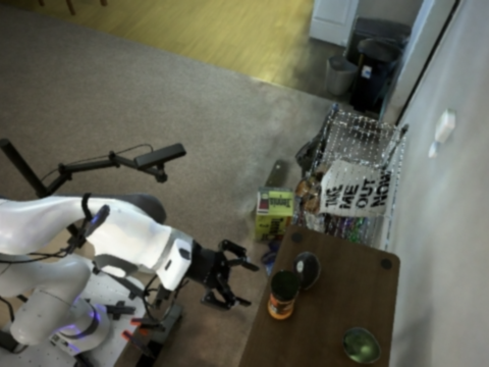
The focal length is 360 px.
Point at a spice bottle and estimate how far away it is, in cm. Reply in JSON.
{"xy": [279, 309], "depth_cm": 73.8}
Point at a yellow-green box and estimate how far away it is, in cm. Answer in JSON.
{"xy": [267, 209], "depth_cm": 224.1}
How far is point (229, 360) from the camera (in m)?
2.003
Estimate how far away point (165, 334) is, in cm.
197.9
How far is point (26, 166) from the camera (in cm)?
118.3
